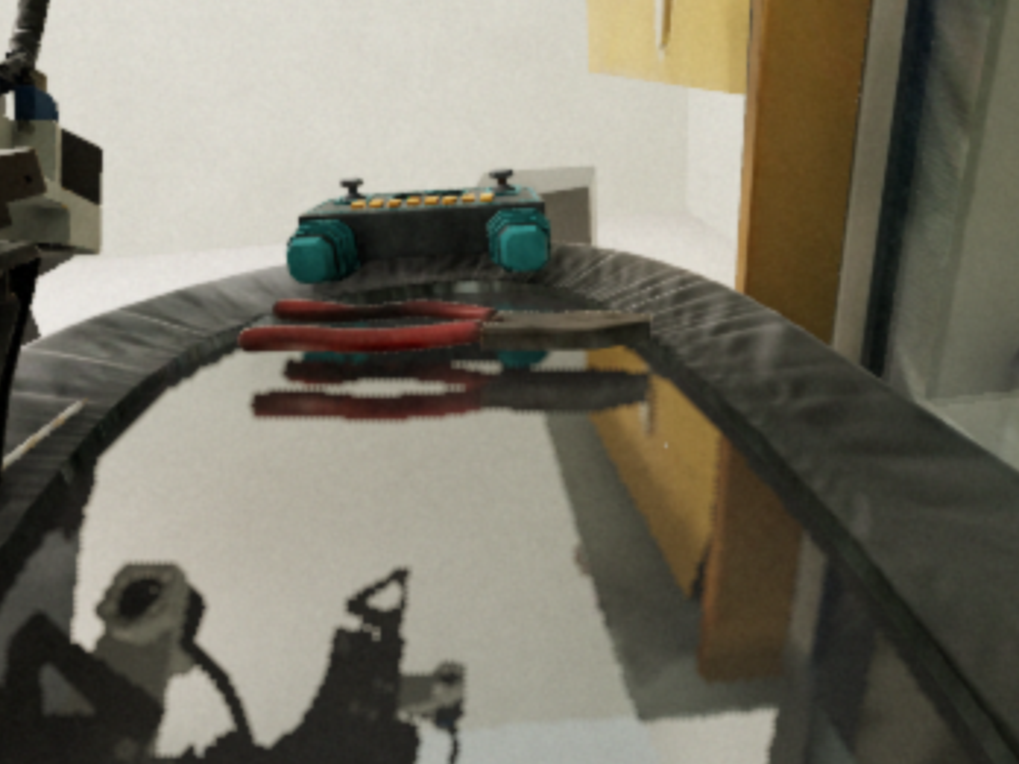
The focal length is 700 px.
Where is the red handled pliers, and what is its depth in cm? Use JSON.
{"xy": [566, 326], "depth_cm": 32.7}
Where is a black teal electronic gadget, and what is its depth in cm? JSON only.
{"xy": [367, 229], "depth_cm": 45.0}
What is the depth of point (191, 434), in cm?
29.4
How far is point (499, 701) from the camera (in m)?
0.167
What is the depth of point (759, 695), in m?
0.164
